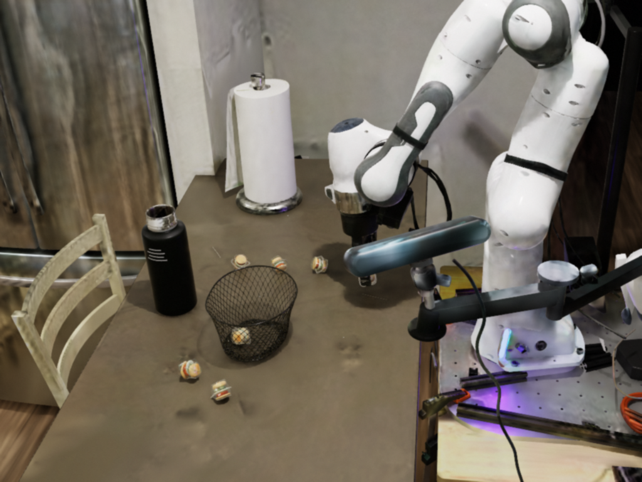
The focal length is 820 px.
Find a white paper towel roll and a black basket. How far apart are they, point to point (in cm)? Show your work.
White paper towel roll: at (258, 125), depth ≈ 195.9 cm
Black basket: at (284, 330), depth ≈ 164.6 cm
Gap across the image ≈ 46.3 cm
Depth gap = 195.9 - 164.6 = 31.3 cm
Total distance = √(gap across the image² + depth gap²) = √(46.3² + 31.3²) = 55.9 cm
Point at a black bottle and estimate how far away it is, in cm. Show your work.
Position in the image: (159, 225)
Opposite edges: (158, 204), (179, 315)
Span in pixels = √((179 - 158)² + (315 - 204)²) = 113 px
Real span ≈ 23.7 cm
Depth = focal length · real span / span in pixels = 820 · 23.7 / 113 = 172.0 cm
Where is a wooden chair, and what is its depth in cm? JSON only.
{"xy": [49, 372], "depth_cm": 176.2}
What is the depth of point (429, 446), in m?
1.569
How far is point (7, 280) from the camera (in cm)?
243.3
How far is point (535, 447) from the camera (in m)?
1.473
